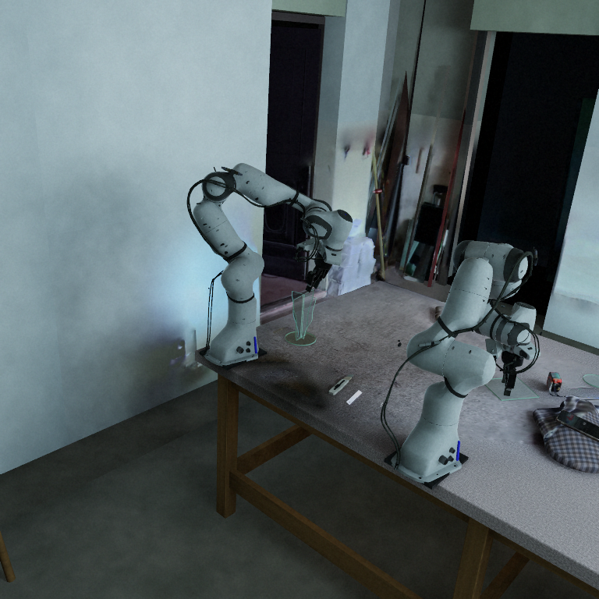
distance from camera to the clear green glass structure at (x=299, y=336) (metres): 2.6
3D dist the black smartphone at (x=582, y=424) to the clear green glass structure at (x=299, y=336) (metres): 1.1
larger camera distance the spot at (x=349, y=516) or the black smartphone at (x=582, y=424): spot at (x=349, y=516)
